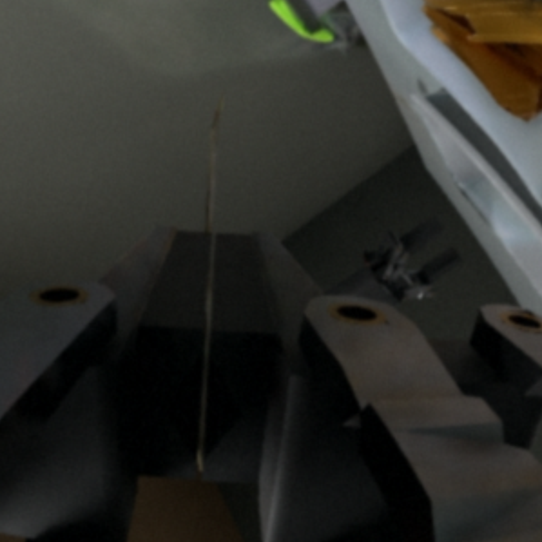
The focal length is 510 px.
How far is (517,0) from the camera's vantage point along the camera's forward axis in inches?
10.54

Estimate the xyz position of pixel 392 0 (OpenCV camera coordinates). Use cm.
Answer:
(11.2, -23.9, 40.2)

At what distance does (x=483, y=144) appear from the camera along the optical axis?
54.5 centimetres

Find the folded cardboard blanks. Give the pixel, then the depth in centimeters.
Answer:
(515, 86), 33.3 centimeters

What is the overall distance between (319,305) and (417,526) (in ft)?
0.093

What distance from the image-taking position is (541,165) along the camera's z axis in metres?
0.380

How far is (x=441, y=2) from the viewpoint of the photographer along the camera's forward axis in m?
0.302

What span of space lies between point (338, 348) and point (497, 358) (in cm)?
1.9

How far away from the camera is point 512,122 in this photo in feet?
1.294

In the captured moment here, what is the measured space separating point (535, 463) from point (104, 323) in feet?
0.121

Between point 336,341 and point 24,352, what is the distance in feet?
0.081

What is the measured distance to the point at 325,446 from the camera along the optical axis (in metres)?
0.047

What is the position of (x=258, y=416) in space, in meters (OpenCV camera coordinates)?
(-0.001, 0.017, 0.060)

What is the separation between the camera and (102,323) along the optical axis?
0.044 m

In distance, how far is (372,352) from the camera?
40mm
